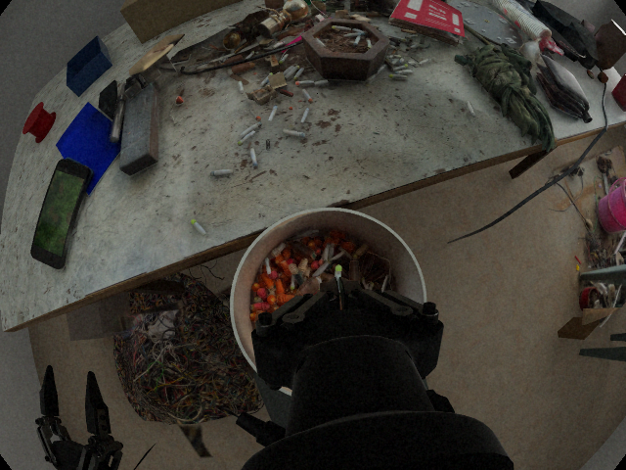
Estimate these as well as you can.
**Tell me the sideways distance I'd have to cover to line up with the grey block seen at <136, 141>. [centimetres] A rough figure will do. Answer in a sentence.**
I'd say 27 cm to the left.

**Should the gripper go up or down in the onboard camera view so it's aimed squarely at the brown hexagonal container seen at <327, 62>? Tell me briefly.**
Up, toward the brown hexagonal container seen at <327, 62>.

**How far across, left or right, is the phone seen at <65, 185> from the jaws? [centimetres] A rough figure will do. Tell me briefly.**
Probably 42 cm to the left.

**What is the depth value of the phone seen at <65, 185>? [centimetres] A rough figure will do. Answer in a sentence.**
Its depth is about 28 cm.

**how far is the grey block seen at <136, 141> in front of gripper along the direction its pointing
[centimetres] A rough figure will do. Tell me briefly.**
The grey block seen at <136, 141>: 7 cm.

